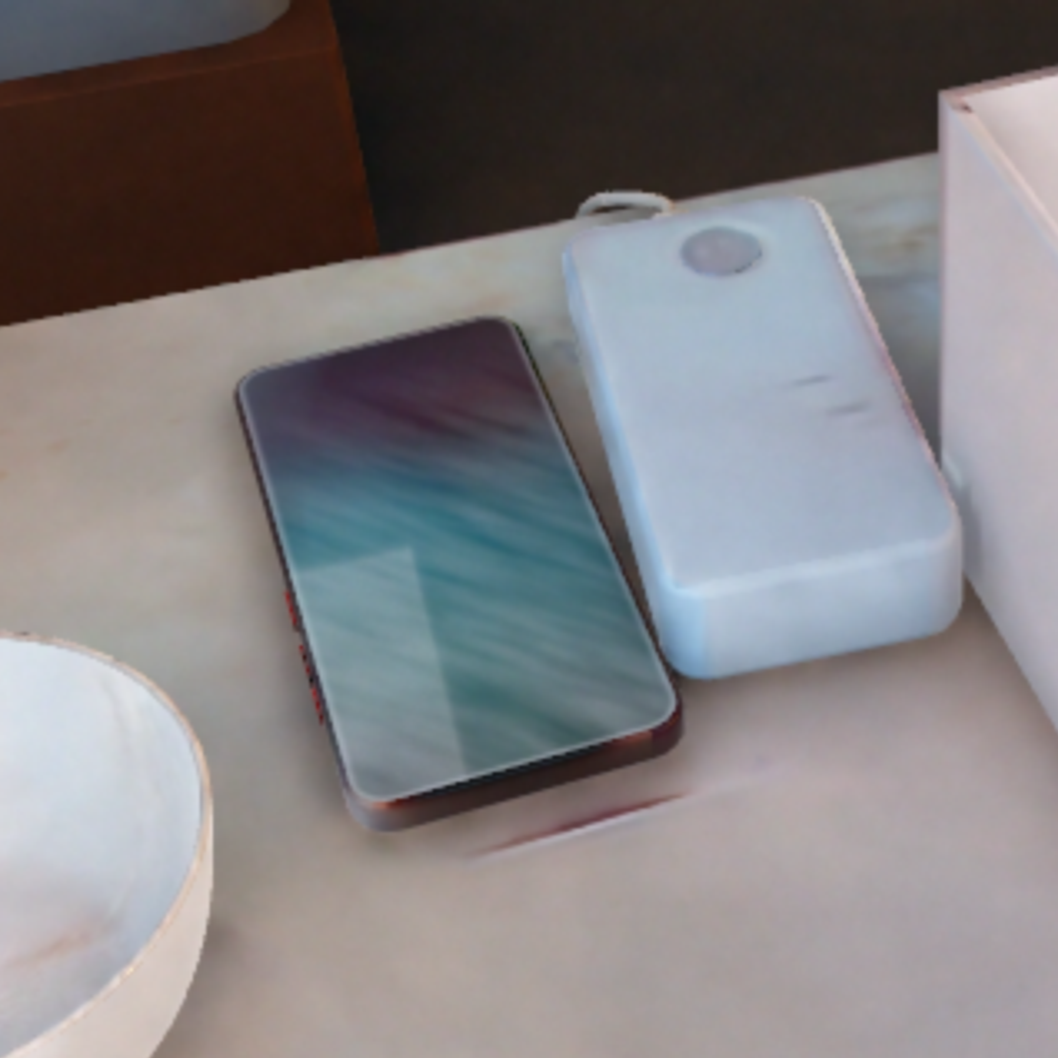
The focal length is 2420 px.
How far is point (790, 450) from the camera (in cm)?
56.7
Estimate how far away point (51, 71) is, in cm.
165.3
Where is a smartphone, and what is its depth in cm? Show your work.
Position in the image: (410, 597)
Opposite edges: (289, 611), (605, 522)
Size in the image = √((605 - 289)² + (611 - 522)²) = 328 px
Actual size ≈ 7.7 cm
Distance = focal length × actual size / size in the image = 2420 × 7.7 / 328 = 56.8 cm
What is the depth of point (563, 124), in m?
2.091
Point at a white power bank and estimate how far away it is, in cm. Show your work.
Position in the image: (730, 321)
Opposite edges: (612, 474), (904, 391)
Size in the image = √((904 - 612)² + (474 - 391)²) = 304 px
Actual size ≈ 7.3 cm
Distance = focal length × actual size / size in the image = 2420 × 7.3 / 304 = 58.1 cm
